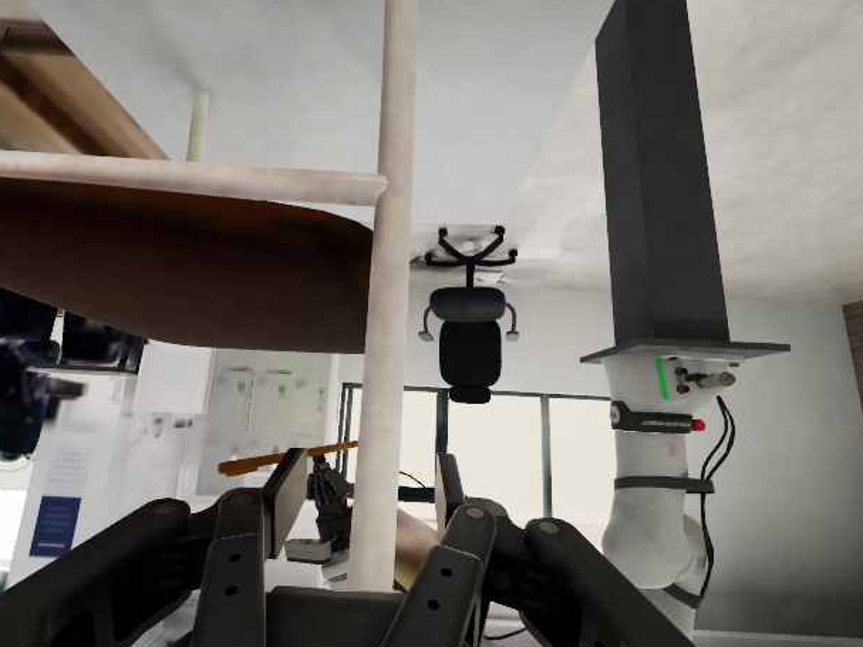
Does the end effector have to travel left to line up with the school chair @ (154, 239)?
Yep
on the wrist cam picture how far up or down is the school chair @ (154, 239) from where the fingers aim
About 9.9 centimetres up.
In end-effector terms, how much left/right and up/down until the tool tip points at the spot at (377, 481)?
Move 0.1 centimetres to the right and 1.4 centimetres down to align with the spot at (377, 481).
Where does the spot at (287, 269) lie vertically with respect to the gripper's line of approach, according to the wrist camera?
8.4 centimetres up relative to the gripper axis.
Compute the distance along the gripper's forward axis from the finger tips to the school chair @ (154, 239).
Approximately 6.1 centimetres.
need to line up on the spot at (381, 553), how much each way
Shift 0.3 centimetres to the right and 4.3 centimetres down.
Gripper needs to go left or right to reach the spot at (287, 269)?
Pretty sure it's left.
fingertips to the spot at (287, 269), forward component along the approach axis only?
That'd be 8.6 centimetres.
